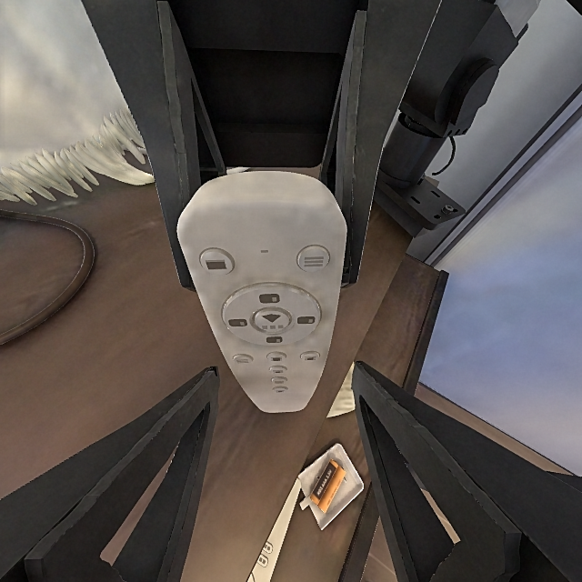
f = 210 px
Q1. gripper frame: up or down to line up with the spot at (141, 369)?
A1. down

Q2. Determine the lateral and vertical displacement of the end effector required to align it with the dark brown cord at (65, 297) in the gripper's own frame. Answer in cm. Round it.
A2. left 20, then down 1

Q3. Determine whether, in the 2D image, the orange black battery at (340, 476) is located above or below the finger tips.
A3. below

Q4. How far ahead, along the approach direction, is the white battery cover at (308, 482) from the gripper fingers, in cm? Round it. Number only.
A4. 6

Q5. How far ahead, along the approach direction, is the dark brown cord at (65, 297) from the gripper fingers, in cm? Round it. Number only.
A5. 11

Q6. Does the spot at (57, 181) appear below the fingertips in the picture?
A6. no

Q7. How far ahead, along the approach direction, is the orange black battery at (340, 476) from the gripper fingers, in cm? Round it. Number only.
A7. 6

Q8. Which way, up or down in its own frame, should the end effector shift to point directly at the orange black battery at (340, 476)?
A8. down

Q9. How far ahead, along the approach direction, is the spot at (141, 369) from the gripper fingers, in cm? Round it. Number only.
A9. 6

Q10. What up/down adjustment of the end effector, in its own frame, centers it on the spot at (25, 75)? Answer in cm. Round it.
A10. up 17

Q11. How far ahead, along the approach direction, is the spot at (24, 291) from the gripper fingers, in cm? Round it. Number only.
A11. 11

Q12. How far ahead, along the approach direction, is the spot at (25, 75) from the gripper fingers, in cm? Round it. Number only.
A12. 17

